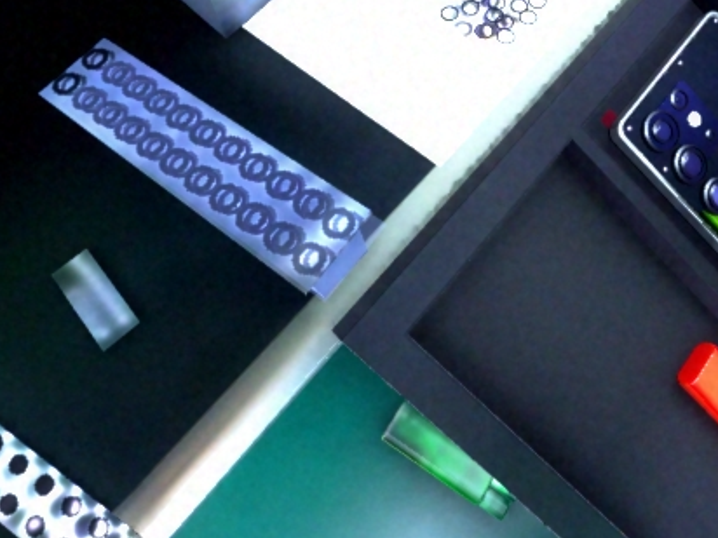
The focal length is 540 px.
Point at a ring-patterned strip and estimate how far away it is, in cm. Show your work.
Position in the image: (272, 197)
Edge pixels: (193, 205), (247, 132)
Size in the image = sqrt((247 - 193)^2 + (205 - 132)^2) = 91 px
Actual size ≈ 4.0 cm
Distance = focal length * actual size / size in the image = 540 * 4.0 / 91 = 23.7 cm
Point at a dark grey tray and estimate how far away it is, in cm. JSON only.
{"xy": [579, 350], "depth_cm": 20.5}
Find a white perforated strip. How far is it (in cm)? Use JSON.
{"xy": [27, 502], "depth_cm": 23.5}
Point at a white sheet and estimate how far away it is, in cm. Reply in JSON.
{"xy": [358, 4], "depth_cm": 33.9}
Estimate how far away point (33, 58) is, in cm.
32.4
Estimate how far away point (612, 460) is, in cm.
20.5
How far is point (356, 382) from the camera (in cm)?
26.3
